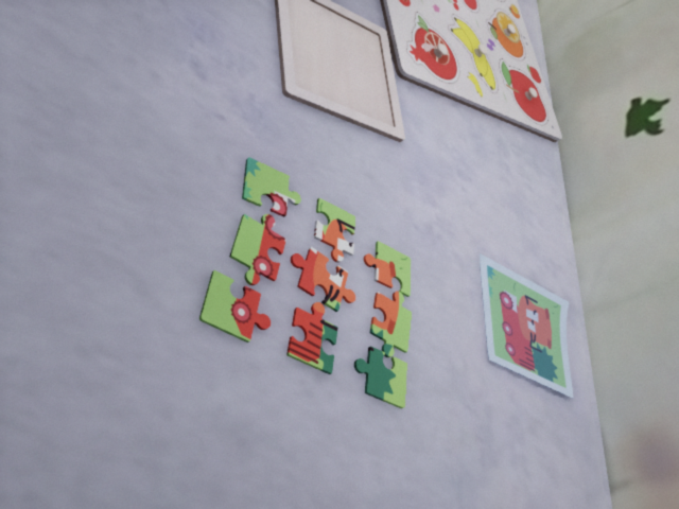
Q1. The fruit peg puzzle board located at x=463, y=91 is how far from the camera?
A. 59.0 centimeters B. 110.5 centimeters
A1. A. 59.0 centimeters

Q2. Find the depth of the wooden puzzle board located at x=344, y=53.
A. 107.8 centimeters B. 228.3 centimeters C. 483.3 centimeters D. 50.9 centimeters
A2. D. 50.9 centimeters

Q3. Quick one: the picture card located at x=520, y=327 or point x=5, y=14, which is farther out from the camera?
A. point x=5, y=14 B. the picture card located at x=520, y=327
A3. B. the picture card located at x=520, y=327

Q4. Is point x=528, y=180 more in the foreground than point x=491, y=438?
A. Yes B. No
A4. B. No

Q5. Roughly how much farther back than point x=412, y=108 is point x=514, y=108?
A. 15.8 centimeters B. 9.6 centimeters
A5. B. 9.6 centimeters

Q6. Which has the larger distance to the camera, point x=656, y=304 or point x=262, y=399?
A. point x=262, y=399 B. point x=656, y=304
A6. B. point x=656, y=304

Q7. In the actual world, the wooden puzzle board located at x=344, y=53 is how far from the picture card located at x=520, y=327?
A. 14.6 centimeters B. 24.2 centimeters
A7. B. 24.2 centimeters

